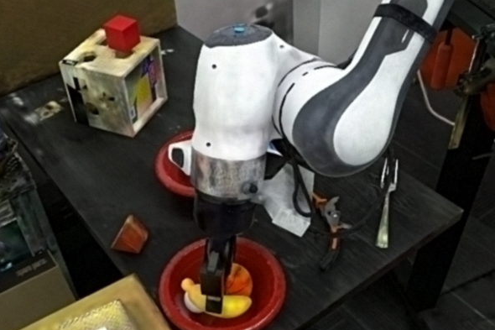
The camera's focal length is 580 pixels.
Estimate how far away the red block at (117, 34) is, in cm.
109.0
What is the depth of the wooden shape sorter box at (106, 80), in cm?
119.3
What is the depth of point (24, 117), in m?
1.229
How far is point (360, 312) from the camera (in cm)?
165.2
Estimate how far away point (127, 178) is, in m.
1.061
